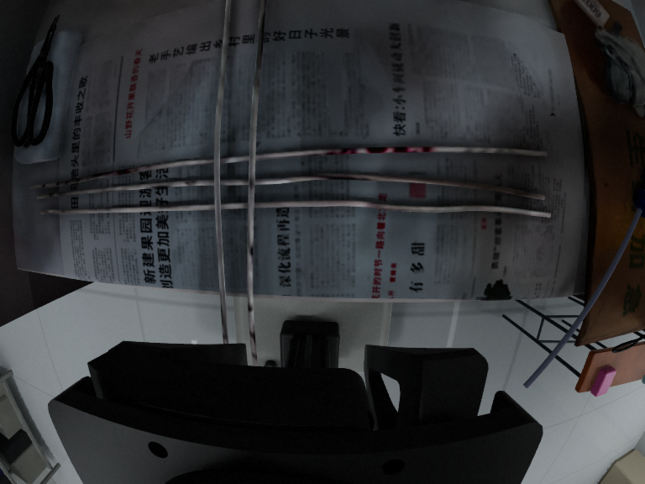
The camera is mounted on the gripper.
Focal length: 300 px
Say whether the black scissors at x=30, y=120 is located less than 0.076 metres from the camera that shot this. -> no
The grey rag at x=620, y=86 is how far from the camera? Use m. Just the number. -> 0.173
What is the depth value of the white rounded rectangular box at x=63, y=44? Use m. Just the number. -> 0.182
what is distance of the spot at pixel x=348, y=111 to the camera
Use m. Just the number. -> 0.222
Depth to the spot at pixel x=484, y=226, please. Use m. Just the number. -> 0.235
How far does the glue stick at x=562, y=340 lie from the point of view of this shot? Use m. Just the number. -> 0.230
